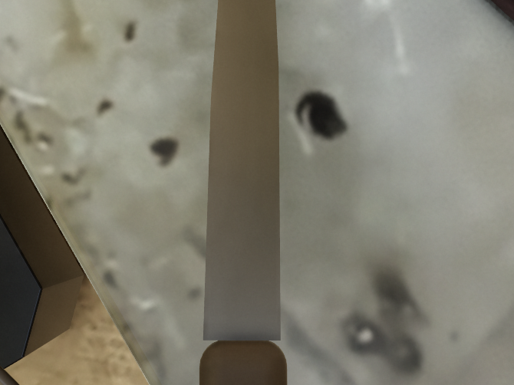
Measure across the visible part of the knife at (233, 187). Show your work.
Actual size ≈ 1.2 cm
Opposite edges: (208, 187), (279, 187)
Apparent size = 279 − 208 = 71 px
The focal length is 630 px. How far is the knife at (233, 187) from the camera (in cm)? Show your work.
Distance = focal length × actual size ÷ apparent size = 630 × 1.2 ÷ 71 = 10.6 cm
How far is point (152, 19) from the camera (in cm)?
20.2
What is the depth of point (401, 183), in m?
0.200
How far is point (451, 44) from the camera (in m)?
0.203
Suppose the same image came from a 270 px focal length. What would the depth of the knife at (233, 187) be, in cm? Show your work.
Distance = focal length × actual size ÷ apparent size = 270 × 1.2 ÷ 71 = 4.6 cm
